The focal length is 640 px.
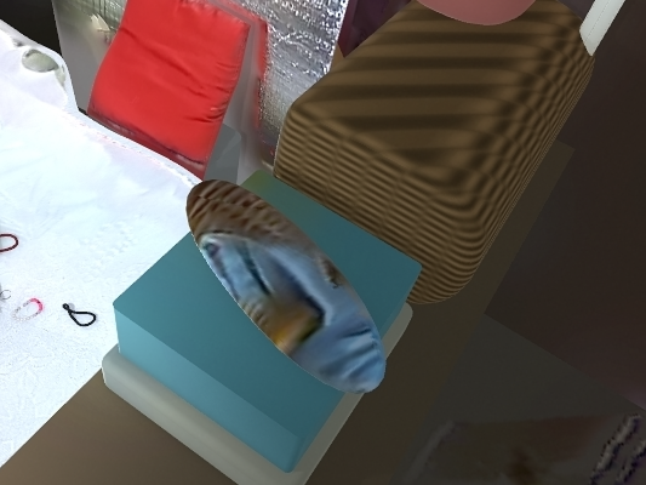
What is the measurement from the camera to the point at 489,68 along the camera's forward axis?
1.102 m

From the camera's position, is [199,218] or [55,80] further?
[55,80]

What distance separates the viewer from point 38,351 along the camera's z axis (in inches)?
48.45

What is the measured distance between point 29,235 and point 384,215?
837 millimetres

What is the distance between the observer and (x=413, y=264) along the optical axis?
95.8 cm

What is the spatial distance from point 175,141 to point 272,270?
36.63 inches

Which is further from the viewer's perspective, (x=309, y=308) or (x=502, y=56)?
(x=502, y=56)

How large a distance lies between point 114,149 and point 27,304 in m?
0.469

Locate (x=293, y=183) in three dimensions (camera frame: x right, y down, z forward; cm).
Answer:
(-4.8, -9.8, 105.7)

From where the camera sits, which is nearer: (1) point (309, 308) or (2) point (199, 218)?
(1) point (309, 308)

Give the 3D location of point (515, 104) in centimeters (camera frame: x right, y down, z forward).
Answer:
(32.1, -22.9, 107.0)

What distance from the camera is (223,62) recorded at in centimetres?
159.7

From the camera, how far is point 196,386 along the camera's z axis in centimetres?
83.3

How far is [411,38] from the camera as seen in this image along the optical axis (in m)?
1.124

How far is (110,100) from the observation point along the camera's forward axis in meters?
1.701

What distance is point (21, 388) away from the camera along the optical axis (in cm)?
117.6

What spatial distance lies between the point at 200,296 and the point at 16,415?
0.544 metres
